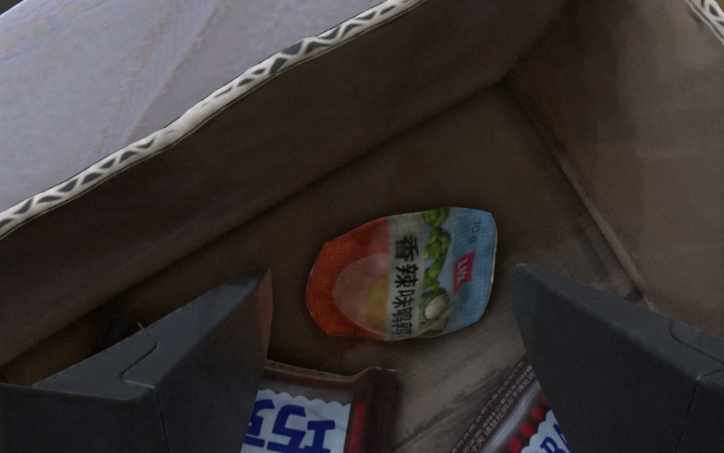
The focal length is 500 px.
Prompt: From the tips of the fingers, how far is it to the point at (383, 183)? Tell me briefly.
Response: 0.038m.

Prompt: How much farther forward along the gripper's axis is the egg snack pack located at (384, 267) than the fingertips? Tell me briefly.
Response: Something like 0.009m.

Prompt: Project the fingertip-to-point at (189, 27) vector onto the approach axis: how long is it? Tell me briefly.
Response: I'd say 0.056m.

Prompt: Side offset from my fingertips to the point at (189, 27)? Tell me briefly.
Response: From here, 0.055m left.

